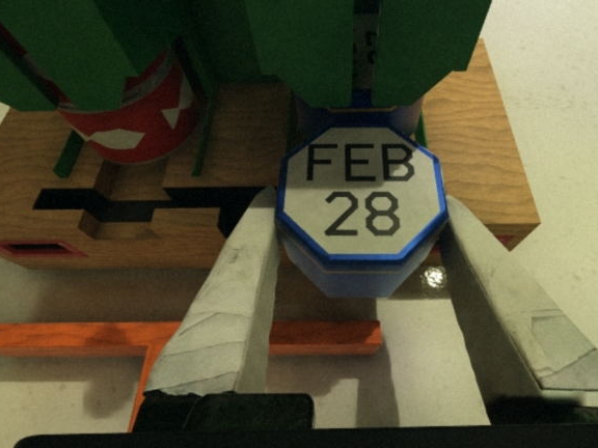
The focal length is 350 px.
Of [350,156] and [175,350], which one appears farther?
[350,156]

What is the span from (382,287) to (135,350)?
0.11 metres

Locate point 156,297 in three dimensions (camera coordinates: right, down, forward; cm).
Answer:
(-7.4, 3.9, 19.4)

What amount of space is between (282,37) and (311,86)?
0.061ft

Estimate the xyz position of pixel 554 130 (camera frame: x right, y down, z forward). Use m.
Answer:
(0.172, -0.063, 0.216)

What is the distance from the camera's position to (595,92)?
227mm

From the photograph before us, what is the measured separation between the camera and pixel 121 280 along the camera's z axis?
201 mm

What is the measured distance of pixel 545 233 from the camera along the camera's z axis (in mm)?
183

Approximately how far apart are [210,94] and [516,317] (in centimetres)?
16.8

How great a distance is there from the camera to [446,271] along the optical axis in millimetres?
106

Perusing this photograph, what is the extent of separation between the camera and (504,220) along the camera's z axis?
13.7cm

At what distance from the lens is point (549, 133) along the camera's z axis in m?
0.21

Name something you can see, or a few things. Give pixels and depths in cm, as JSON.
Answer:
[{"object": "tuna can", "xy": [133, 137], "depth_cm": 15.5}]

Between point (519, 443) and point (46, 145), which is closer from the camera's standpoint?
point (519, 443)

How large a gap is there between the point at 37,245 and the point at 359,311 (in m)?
0.16

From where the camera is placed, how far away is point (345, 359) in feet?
0.55

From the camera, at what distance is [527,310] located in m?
0.07

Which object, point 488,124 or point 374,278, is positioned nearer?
point 374,278
